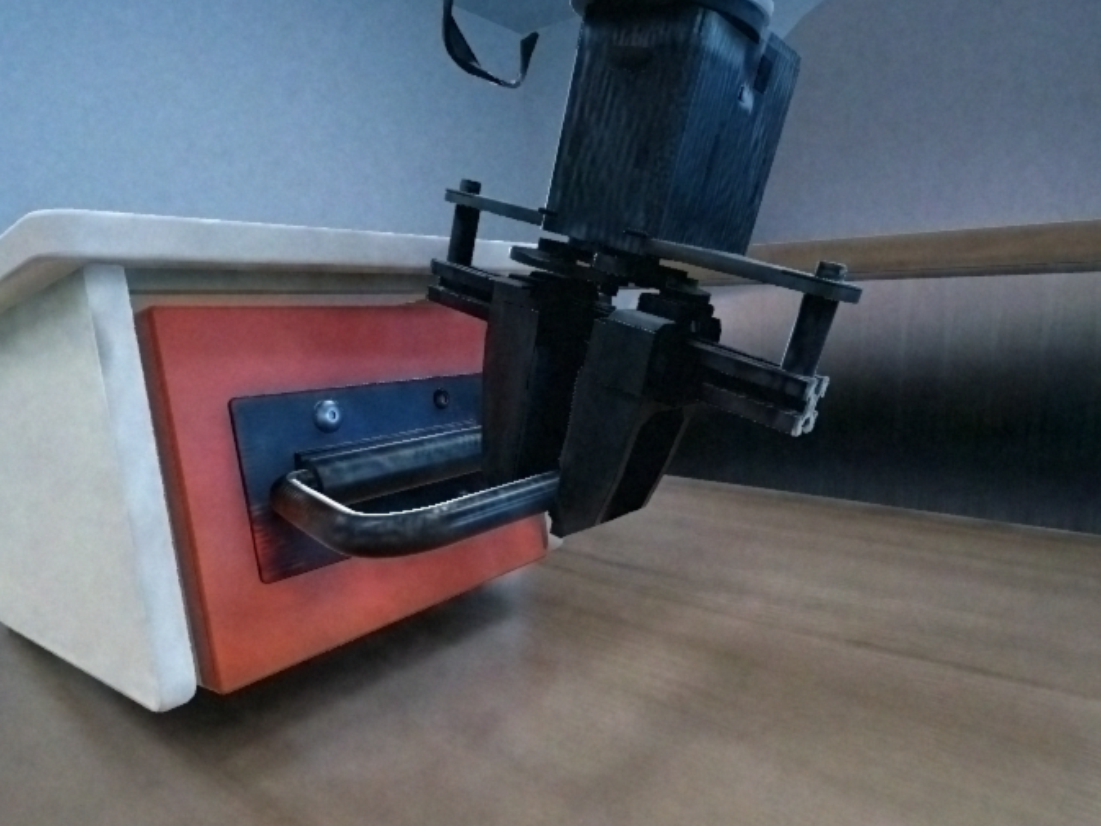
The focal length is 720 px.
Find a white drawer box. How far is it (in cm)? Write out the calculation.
Location: (298, 465)
Edges: (139, 214), (325, 651)
Size in the image = √((325 − 139)² + (651 − 214)²) = 475 px
Real size ≈ 10.8 cm
Distance = focal length × real size ÷ size in the image = 720 × 10.8 ÷ 475 = 16.4 cm
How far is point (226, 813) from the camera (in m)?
0.150
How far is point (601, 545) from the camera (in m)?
0.313
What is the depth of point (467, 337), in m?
0.223
